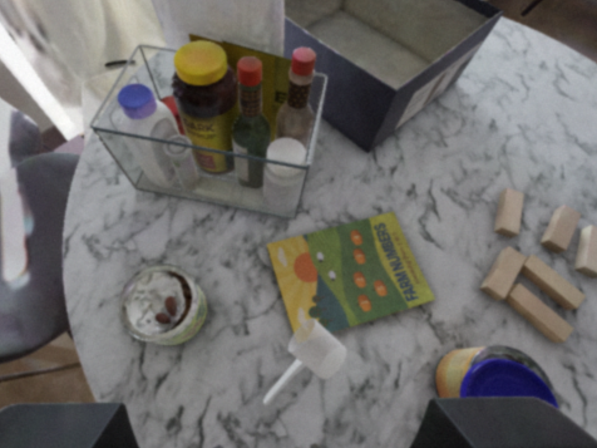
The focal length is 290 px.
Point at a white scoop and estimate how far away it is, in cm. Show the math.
Position in the image: (332, 355)
Opposite edges: (266, 405), (331, 335)
Size in the image = sqrt((331 - 266)^2 + (405 - 335)^2) = 96 px
Actual size: about 10.4 cm
Depth = focal length * actual size / size in the image = 290 * 10.4 / 96 = 31.4 cm
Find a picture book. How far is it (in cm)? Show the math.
Position in the image: (335, 293)
Opposite edges: (281, 294), (412, 253)
Size in the image = sqrt((412 - 281)^2 + (294 - 253)^2) = 137 px
Actual size: about 19.0 cm
Depth = focal length * actual size / size in the image = 290 * 19.0 / 137 = 40.2 cm
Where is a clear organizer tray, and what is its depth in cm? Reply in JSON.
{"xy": [232, 187], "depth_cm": 37.5}
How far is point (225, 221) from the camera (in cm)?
41.9
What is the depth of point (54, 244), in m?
0.731
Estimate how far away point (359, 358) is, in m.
0.351
